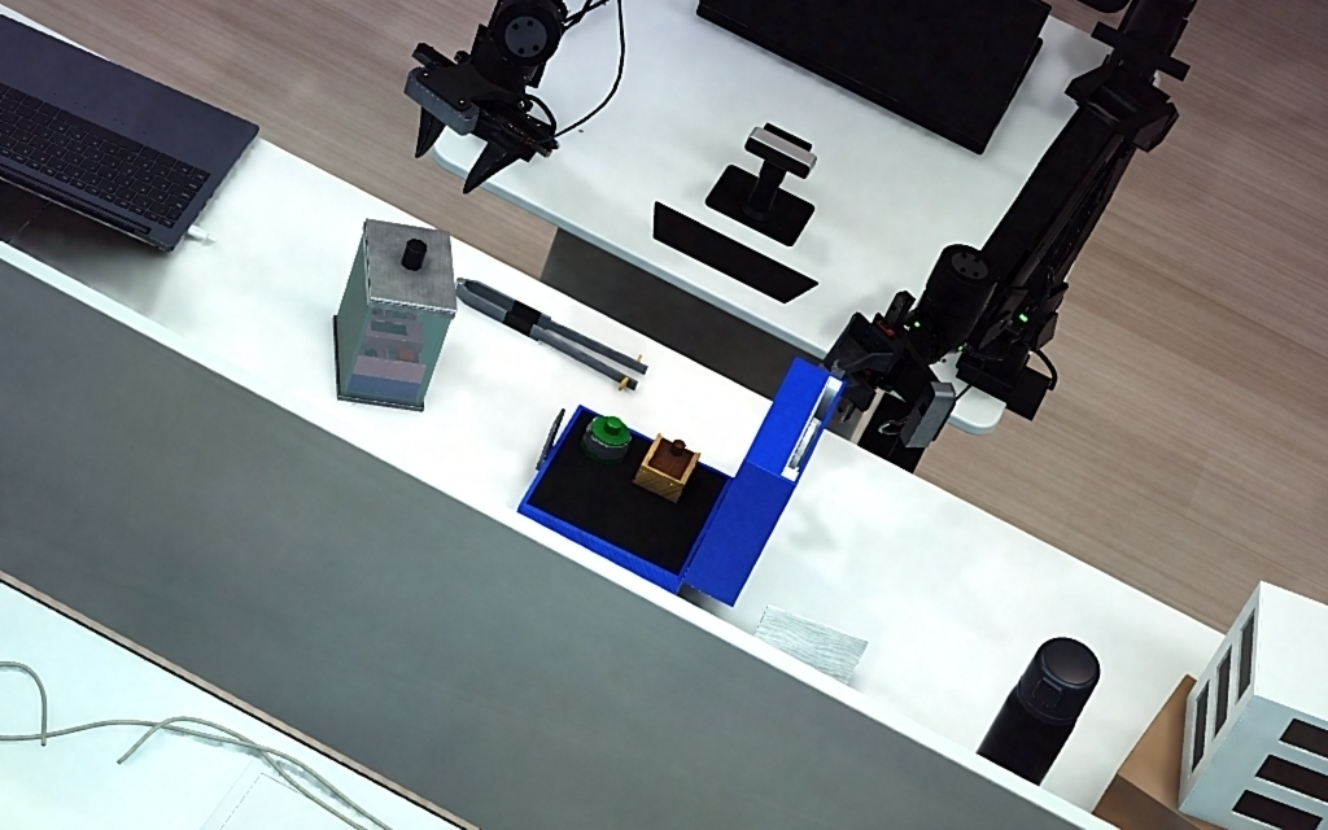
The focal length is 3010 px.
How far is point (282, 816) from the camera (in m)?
2.524
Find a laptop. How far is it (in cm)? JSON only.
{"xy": [126, 158], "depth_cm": 305.6}
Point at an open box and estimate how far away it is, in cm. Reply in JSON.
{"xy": [673, 488], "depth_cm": 287.7}
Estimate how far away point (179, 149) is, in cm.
309.4
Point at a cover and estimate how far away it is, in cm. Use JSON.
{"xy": [407, 279], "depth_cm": 286.5}
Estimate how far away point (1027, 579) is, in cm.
303.3
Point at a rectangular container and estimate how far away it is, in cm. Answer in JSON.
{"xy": [400, 350], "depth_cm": 288.2}
